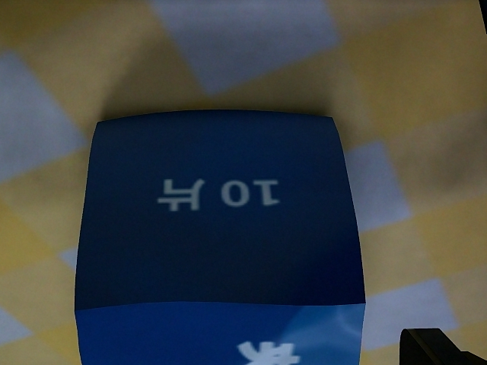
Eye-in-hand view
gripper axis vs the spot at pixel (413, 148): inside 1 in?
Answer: no
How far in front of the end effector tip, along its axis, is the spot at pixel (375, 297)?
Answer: 1.6 in
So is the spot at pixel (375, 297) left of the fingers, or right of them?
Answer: right
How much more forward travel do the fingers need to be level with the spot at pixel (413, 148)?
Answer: 0.3 in
